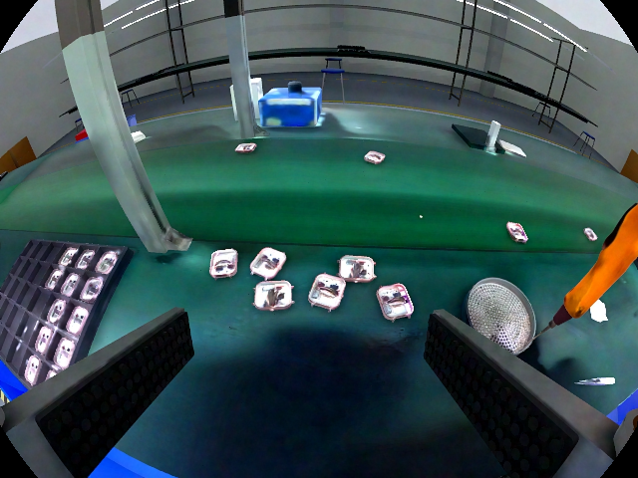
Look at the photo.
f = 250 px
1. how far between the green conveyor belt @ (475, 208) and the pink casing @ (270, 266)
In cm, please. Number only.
39.9
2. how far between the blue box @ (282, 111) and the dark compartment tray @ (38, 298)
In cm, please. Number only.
77.1
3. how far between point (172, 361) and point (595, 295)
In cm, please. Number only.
31.7
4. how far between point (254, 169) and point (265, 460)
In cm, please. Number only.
51.3
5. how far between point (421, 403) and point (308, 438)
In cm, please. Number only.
12.2
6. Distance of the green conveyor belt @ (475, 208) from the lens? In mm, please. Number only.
437
